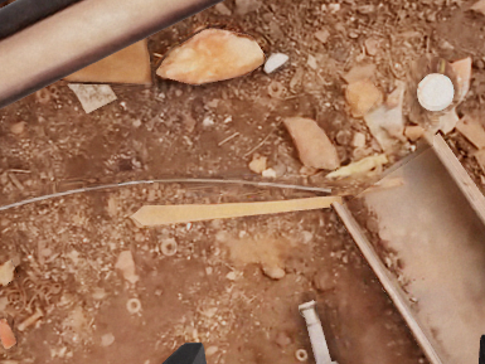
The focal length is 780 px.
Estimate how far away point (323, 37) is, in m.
0.80
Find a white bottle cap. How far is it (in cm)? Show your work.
Location: (436, 91)
Edges: (435, 73), (435, 110)
Size in the image = 110 - 73 = 37 px
True size ~ 3.7 cm
Distance = focal length * true size / size in the image = 780 * 3.7 / 37 = 78.0 cm
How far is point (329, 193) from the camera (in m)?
0.76
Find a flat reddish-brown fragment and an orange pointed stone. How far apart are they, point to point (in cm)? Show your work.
Flat reddish-brown fragment: pixel (306, 142), depth ~ 77.5 cm
Orange pointed stone: pixel (231, 52), depth ~ 78.3 cm
Offset in the image plane ~ 11.9 cm
Depth offset = 78.3 - 77.5 = 0.8 cm
Total distance = sqrt(offset in the image plane**2 + depth offset**2) = sqrt(11.9**2 + 0.8**2) = 11.9 cm
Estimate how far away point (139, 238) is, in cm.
78.9
